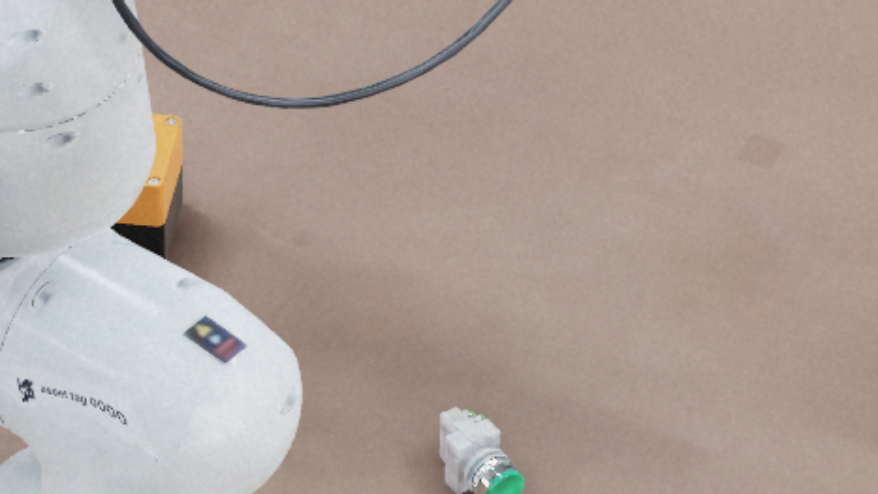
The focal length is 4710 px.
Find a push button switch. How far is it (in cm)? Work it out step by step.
Pixel: (476, 444)
Endpoints: (445, 474), (500, 447)
Apparent size = sqrt((500 - 445)^2 + (474 - 447)^2) = 61 px
Real size: about 3.6 cm
Depth = focal length * real size / apparent size = 4710 * 3.6 / 61 = 278.0 cm
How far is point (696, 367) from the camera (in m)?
2.86
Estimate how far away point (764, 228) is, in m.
2.96
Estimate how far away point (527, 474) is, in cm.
278.1
